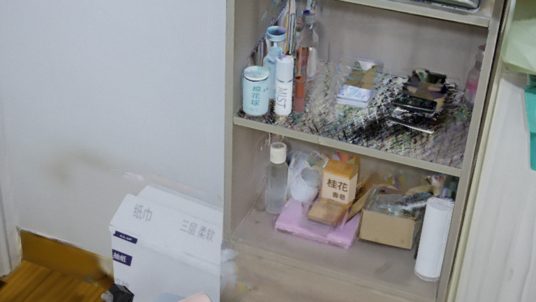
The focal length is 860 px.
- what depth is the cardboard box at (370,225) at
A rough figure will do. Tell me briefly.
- Maybe 1.8 metres.
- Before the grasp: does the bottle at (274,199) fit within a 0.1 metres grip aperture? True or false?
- true
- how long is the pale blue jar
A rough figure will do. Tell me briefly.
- Approximately 0.1 metres.
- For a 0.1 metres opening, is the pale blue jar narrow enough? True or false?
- true
